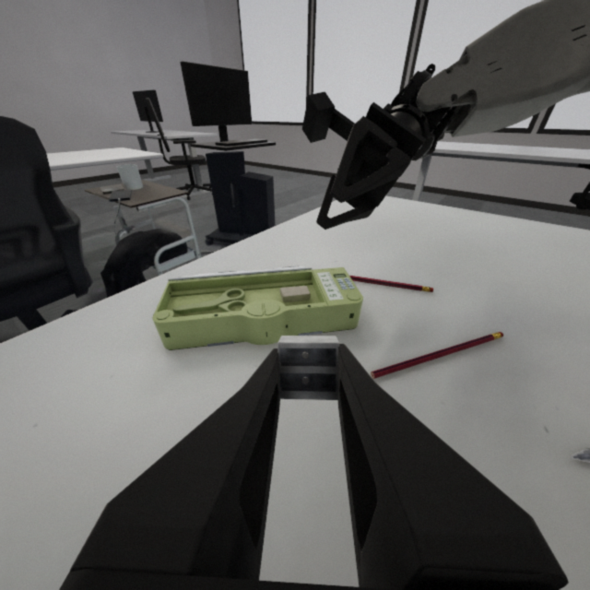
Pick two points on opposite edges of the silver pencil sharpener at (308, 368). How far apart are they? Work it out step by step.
True size ~ 2.6 cm
Endpoints: (308, 335), (308, 399)
Size in the image = 399 - 335 = 64 px
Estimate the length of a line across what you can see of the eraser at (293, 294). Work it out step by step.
True size ~ 3.8 cm
Endpoints: (281, 295), (309, 293)
Size in the image = sqrt((309 - 281)**2 + (295 - 293)**2) = 28 px
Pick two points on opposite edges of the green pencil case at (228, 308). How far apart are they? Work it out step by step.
True size ~ 24.9 cm
Endpoints: (153, 315), (363, 298)
Size in the image = sqrt((363 - 153)**2 + (315 - 298)**2) = 211 px
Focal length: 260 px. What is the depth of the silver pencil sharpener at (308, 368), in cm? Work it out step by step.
Distance = focal length * true size / size in the image = 260 * 2.6 / 64 = 10.6 cm
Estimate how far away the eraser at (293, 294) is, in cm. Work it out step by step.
Distance = focal length * true size / size in the image = 260 * 3.8 / 28 = 35.3 cm
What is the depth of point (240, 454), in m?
0.057
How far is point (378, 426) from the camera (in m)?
0.058
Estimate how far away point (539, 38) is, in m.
0.268
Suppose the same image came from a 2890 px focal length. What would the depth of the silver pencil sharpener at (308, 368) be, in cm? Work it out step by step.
Distance = focal length * true size / size in the image = 2890 * 2.6 / 64 = 117.4 cm
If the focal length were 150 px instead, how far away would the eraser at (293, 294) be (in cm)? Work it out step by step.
Distance = focal length * true size / size in the image = 150 * 3.8 / 28 = 20.4 cm
